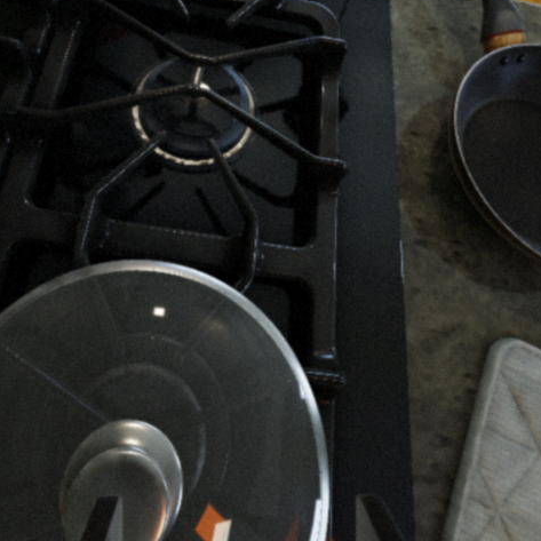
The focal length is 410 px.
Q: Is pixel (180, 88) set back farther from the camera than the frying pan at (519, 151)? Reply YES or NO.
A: NO
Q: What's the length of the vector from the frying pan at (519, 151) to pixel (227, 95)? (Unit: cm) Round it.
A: ~26 centimetres
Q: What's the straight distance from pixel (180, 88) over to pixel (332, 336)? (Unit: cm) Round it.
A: It comes to 19 centimetres.
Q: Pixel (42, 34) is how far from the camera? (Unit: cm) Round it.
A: Roughly 25 centimetres from the viewpoint.
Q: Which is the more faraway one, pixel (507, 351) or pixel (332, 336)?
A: Pixel (507, 351) is the more distant one.
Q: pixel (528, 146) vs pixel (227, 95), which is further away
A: Pixel (528, 146).
